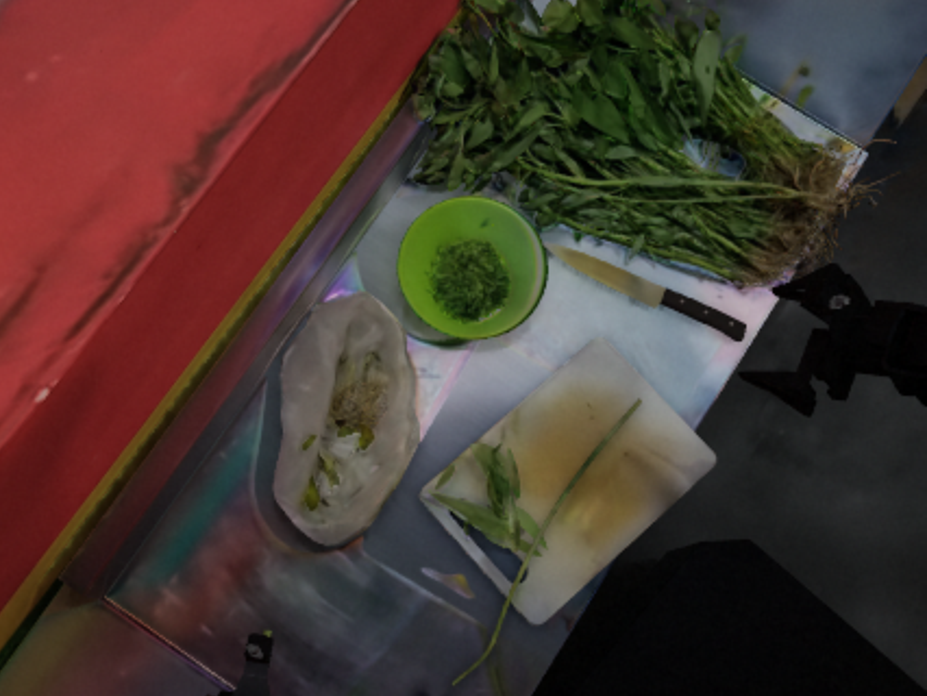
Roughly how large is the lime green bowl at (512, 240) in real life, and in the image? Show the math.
True size ~ 18.3 cm
Edges: (396, 267), (547, 267)
Size in pixels = 547 - 396 = 151 px
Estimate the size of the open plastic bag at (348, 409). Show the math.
True size ~ 29.6 cm
Edges: (341, 543), (356, 291)
Size in pixels = sqrt((356 - 341)**2 + (543 - 291)**2) = 252 px
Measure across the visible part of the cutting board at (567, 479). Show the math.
True size ~ 21.2 cm
Edges: (507, 413), (628, 545)
Size in pixels = sqrt((628 - 507)**2 + (545 - 413)**2) = 179 px
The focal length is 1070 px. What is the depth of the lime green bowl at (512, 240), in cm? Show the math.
Distance from the camera = focal length * true size / size in pixels = 1070 * 18.3 / 151 = 129.7 cm
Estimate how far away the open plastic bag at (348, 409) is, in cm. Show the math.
Distance from the camera = focal length * true size / size in pixels = 1070 * 29.6 / 252 = 125.7 cm
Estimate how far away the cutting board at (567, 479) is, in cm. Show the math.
Distance from the camera = focal length * true size / size in pixels = 1070 * 21.2 / 179 = 126.7 cm
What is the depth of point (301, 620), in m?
1.256
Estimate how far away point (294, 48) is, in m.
0.951
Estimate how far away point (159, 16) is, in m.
0.953
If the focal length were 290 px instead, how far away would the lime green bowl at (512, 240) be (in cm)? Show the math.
Distance from the camera = focal length * true size / size in pixels = 290 * 18.3 / 151 = 35.1 cm
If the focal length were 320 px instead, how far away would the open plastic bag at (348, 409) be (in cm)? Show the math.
Distance from the camera = focal length * true size / size in pixels = 320 * 29.6 / 252 = 37.6 cm
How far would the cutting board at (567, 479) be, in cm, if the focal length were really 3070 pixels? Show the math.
Distance from the camera = focal length * true size / size in pixels = 3070 * 21.2 / 179 = 363.6 cm
